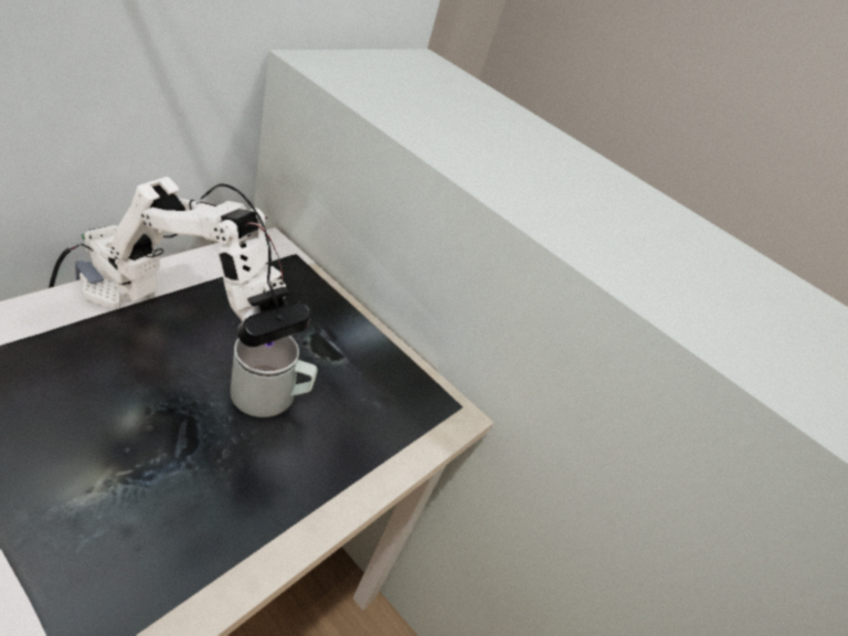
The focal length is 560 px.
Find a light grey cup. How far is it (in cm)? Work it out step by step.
Location: (263, 368)
Opposite edges: (231, 376), (315, 376)
Apparent size = 315 - 231 = 84 px
True size ~ 11.5 cm
Depth = focal length * true size / apparent size = 560 * 11.5 / 84 = 76.7 cm
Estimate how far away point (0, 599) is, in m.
0.559
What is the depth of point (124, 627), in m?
0.570
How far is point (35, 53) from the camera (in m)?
0.742
